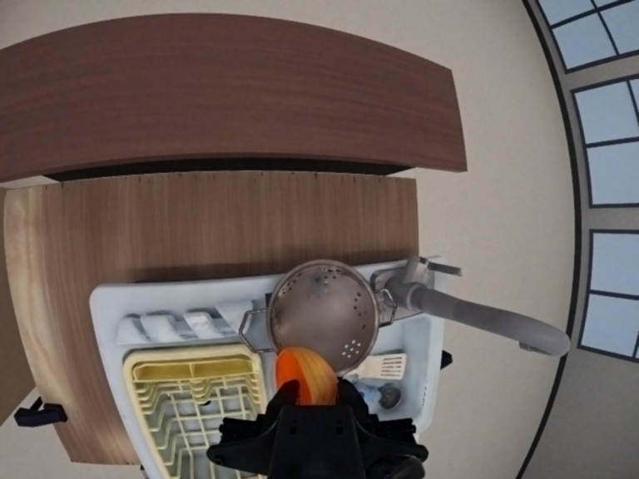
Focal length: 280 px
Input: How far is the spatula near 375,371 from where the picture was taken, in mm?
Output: 354 millimeters
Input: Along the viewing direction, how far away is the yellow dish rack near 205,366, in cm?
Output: 24 centimeters
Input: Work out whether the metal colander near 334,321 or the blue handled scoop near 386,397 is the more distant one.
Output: The blue handled scoop
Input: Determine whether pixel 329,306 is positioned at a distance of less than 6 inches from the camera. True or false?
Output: False
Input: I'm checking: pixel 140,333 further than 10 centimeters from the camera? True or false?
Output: True
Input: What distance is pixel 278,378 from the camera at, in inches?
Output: 7 inches
